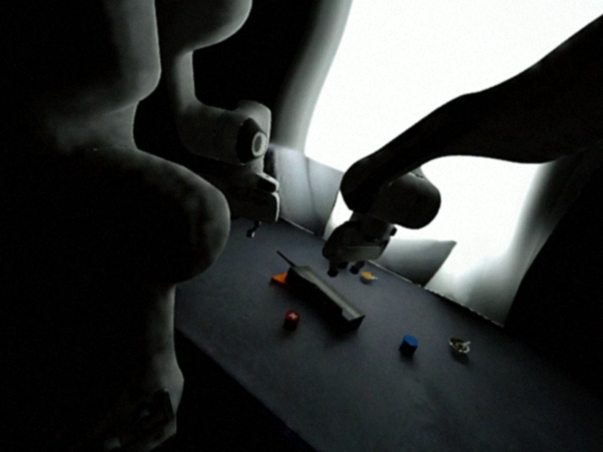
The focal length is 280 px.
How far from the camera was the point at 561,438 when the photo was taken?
0.541 metres

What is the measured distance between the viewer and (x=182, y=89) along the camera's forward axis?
46.9 centimetres

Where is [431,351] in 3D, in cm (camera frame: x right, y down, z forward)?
(29.3, 28.6, 66.0)

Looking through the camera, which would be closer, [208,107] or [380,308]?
[208,107]

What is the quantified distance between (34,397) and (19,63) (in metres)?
0.384

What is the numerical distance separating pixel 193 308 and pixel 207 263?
0.422 meters

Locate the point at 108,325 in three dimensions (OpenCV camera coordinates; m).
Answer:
(-0.204, 0.105, 0.291)

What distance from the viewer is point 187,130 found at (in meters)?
0.507

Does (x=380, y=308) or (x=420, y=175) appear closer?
(x=420, y=175)

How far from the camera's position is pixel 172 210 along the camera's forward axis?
0.705 ft

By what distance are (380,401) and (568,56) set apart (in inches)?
21.56

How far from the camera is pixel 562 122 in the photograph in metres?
0.296

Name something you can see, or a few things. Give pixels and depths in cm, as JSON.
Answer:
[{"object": "black handheld electronics", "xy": [344, 319], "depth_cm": 61.7}]

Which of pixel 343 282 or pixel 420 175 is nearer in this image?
pixel 420 175

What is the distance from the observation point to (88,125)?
24.2cm

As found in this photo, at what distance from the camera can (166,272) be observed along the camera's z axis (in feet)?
0.748

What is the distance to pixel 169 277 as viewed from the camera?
23.4 cm

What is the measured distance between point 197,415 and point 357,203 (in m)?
0.451
